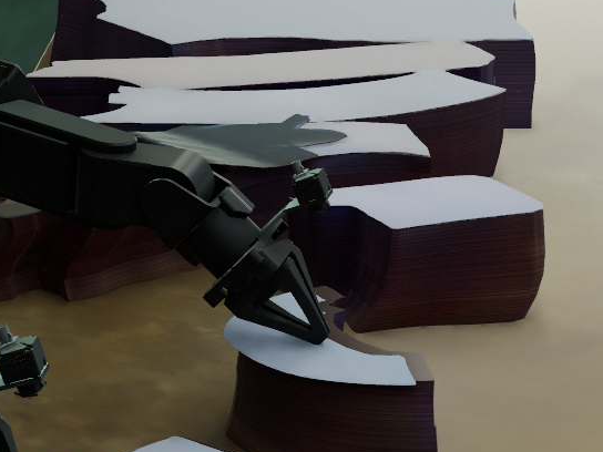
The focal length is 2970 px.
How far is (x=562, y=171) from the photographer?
3.46 metres

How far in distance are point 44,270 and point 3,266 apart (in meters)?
0.05

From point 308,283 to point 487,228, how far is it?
410 millimetres

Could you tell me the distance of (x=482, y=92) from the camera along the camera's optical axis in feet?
11.05

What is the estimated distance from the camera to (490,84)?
11.577 feet

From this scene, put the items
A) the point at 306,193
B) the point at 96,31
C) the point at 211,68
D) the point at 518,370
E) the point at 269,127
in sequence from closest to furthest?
the point at 306,193 < the point at 518,370 < the point at 269,127 < the point at 211,68 < the point at 96,31

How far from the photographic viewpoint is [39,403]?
8.725 feet

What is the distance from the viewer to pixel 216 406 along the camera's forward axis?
268.0 centimetres

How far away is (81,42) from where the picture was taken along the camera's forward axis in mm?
3676

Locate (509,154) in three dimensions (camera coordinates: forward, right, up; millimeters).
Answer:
(3513, 245, 84)

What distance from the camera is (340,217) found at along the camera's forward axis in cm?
294.0

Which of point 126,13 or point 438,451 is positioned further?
point 126,13

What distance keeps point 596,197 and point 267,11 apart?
20.75 inches

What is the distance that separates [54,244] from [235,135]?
0.965 feet

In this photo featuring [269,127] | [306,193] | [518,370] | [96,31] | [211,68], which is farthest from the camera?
[96,31]

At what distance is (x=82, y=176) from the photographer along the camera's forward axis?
252.8cm

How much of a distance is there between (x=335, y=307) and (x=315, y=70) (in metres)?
0.82

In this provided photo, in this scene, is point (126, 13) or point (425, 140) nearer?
point (425, 140)

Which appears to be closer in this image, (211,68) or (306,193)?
(306,193)

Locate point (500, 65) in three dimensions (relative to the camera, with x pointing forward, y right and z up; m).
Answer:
(3.623, 0.242, 0.195)

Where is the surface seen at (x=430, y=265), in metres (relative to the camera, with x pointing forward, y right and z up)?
(2.890, 0.125, -0.038)

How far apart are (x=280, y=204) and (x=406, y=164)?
0.14m

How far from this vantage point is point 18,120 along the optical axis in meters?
2.57
